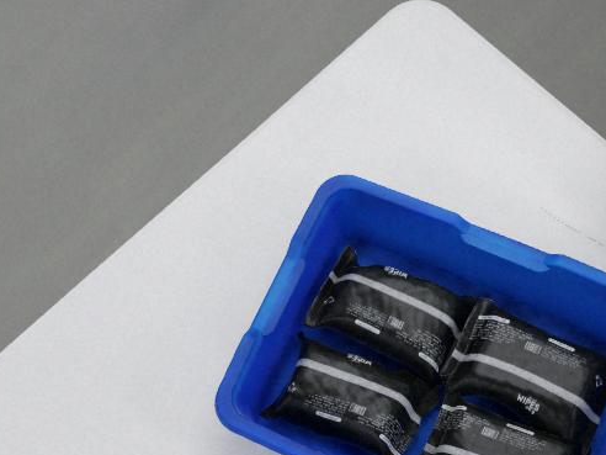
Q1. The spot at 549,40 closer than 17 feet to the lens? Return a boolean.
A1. True

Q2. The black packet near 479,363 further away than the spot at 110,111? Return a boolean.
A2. False

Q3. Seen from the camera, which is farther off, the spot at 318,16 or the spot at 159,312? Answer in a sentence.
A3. Comparing the spot at 318,16 with the spot at 159,312, the object at greater depth is the spot at 318,16.

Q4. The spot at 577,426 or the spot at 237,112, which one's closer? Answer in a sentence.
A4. Of the two, the spot at 237,112 and the spot at 577,426, the one nearest the camera is the spot at 577,426.

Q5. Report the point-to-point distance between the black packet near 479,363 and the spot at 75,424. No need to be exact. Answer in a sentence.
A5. The distance separating the black packet near 479,363 and the spot at 75,424 is roughly 1 foot.

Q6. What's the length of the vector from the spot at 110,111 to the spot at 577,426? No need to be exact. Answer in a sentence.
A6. The actual distance between the spot at 110,111 and the spot at 577,426 is close to 4 feet.

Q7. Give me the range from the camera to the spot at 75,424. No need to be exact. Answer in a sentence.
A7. The spot at 75,424 has a depth from the camera of 6 feet.

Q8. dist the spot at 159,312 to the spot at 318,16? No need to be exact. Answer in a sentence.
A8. Going straight from the spot at 159,312 to the spot at 318,16 covers 3 feet.

